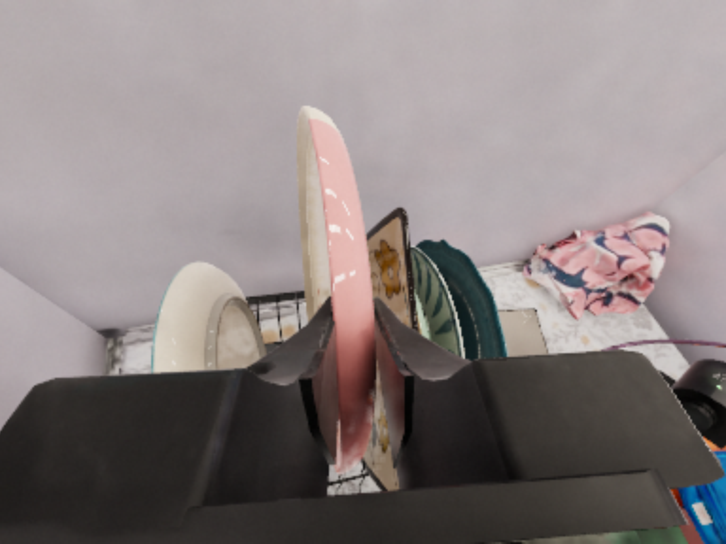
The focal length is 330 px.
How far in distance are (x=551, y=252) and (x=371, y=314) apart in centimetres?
79.7

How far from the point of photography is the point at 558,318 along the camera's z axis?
2.372 ft

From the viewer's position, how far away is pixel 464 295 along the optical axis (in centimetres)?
28.9

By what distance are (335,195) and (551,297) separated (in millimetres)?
782

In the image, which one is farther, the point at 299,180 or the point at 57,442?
the point at 299,180

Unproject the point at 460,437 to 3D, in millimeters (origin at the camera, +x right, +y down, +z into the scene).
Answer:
(12, 21, 41)

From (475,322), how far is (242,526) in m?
0.272

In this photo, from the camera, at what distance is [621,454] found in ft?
0.094

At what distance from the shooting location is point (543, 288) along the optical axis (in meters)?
0.762

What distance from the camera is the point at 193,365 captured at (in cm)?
21.7

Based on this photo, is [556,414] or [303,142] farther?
[303,142]

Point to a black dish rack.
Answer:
(265, 297)

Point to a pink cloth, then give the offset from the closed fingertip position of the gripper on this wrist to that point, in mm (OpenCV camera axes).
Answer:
[596,272], offset (519, -6, 563)

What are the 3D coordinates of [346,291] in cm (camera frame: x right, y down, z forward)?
(-0.5, 0.7, 11.2)

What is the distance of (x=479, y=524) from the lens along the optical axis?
0.082 feet

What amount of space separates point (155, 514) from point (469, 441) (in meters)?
0.031

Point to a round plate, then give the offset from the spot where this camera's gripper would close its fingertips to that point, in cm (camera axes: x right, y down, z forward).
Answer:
(343, 282), offset (-0.3, -0.5, -3.2)

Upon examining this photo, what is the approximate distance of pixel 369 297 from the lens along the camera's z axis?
0.390ft

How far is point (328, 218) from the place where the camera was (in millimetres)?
113
